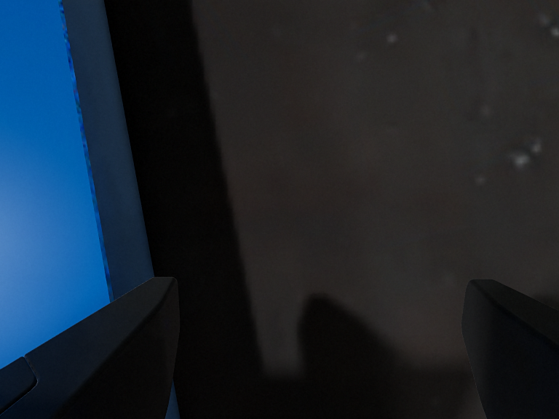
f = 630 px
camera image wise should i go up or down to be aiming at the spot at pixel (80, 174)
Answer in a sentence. Aiming the end effector at the spot at pixel (80, 174) requires, in the camera image, a move up.
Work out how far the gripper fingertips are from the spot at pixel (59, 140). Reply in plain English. Straight-line range from the fingertips to the spot at pixel (59, 140): 0.057 meters.
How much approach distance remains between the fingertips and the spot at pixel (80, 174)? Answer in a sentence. Along where the gripper points, the separation between its tips and the spot at pixel (80, 174) is 0.015 meters.
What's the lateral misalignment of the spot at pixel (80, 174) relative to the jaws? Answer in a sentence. With respect to the gripper tips, the lateral displacement of the spot at pixel (80, 174) is 0.044 meters left.
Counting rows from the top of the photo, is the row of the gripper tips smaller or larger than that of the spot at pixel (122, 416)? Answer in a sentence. The row number is smaller for the gripper tips.
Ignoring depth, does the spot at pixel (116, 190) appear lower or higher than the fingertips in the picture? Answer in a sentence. The spot at pixel (116, 190) is higher in the picture.
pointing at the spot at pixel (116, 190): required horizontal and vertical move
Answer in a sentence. Lining up the fingers on the spot at pixel (116, 190) means moving them 0.041 meters left and 0.011 meters up.
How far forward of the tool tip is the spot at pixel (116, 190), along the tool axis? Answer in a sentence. Ignoring sideways offset, the spot at pixel (116, 190) is ahead of the fingertips along the gripper's axis by 0.030 meters.
